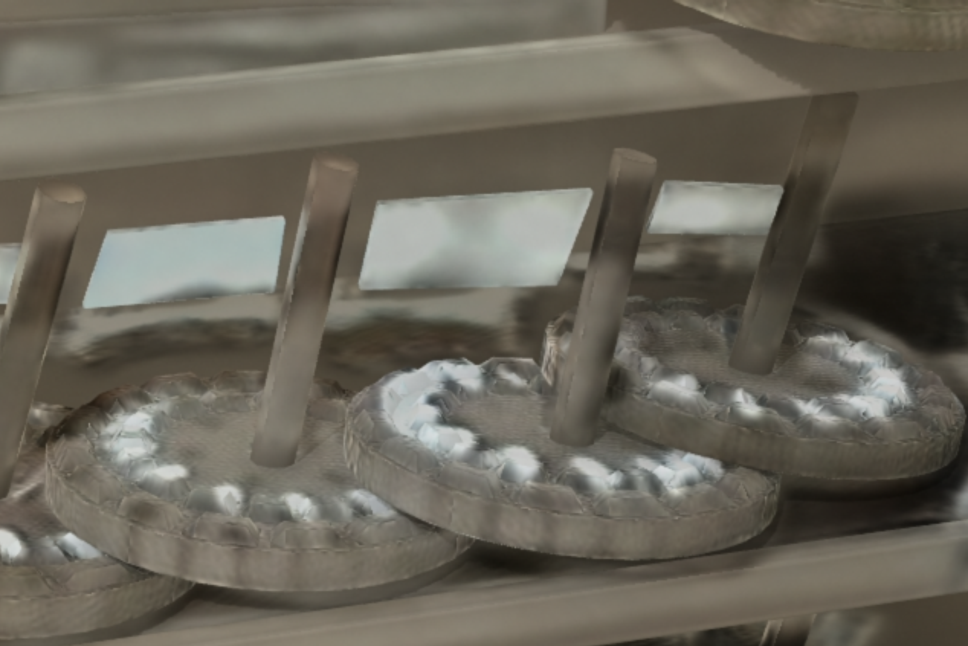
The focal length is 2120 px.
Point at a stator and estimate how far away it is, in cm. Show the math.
Pixel: (483, 428)
Endpoints: (349, 404), (769, 524)
Apparent span = sqrt((769 - 349)^2 + (524 - 404)^2) = 437 px
True span ≈ 12.7 cm
Distance from the camera = focal length * true span / apparent span = 2120 * 12.7 / 437 = 61.6 cm
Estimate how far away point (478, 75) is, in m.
0.51
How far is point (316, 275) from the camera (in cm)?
60.2
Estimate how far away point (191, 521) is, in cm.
57.9
